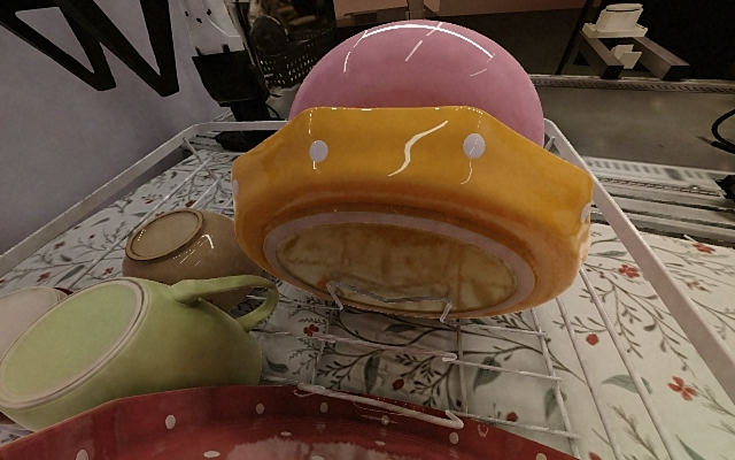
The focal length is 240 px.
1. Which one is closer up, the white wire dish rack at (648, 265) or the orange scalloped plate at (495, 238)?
orange scalloped plate
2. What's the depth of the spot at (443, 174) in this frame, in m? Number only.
0.068
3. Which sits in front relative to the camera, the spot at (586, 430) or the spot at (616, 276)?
spot at (586, 430)
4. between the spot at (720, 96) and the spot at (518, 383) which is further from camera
spot at (720, 96)
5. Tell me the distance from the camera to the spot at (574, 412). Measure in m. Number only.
0.172
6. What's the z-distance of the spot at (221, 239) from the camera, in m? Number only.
0.209
